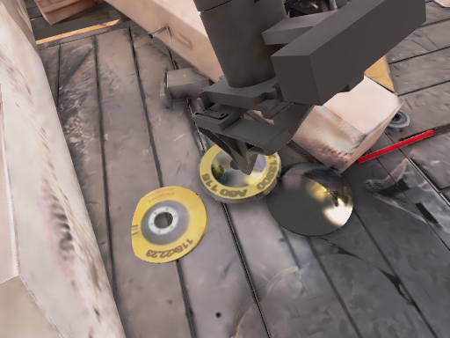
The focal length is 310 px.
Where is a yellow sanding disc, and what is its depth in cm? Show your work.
Position in the image: (183, 241)
Edge pixels: (131, 224), (207, 224)
Apparent size = 207 − 131 = 76 px
Actual size ≈ 9.5 cm
Depth = focal length × actual size ÷ apparent size = 310 × 9.5 ÷ 76 = 38.8 cm
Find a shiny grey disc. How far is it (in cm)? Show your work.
Position in the image: (327, 206)
Edge pixels: (277, 181), (346, 221)
Apparent size = √((346 − 277)² + (221 − 181)²) = 80 px
Actual size ≈ 9.2 cm
Depth = focal length × actual size ÷ apparent size = 310 × 9.2 ÷ 80 = 35.6 cm
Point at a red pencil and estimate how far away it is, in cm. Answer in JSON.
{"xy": [388, 150], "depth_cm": 39.6}
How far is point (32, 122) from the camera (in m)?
0.354
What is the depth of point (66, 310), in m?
0.217
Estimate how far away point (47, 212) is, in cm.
27.0
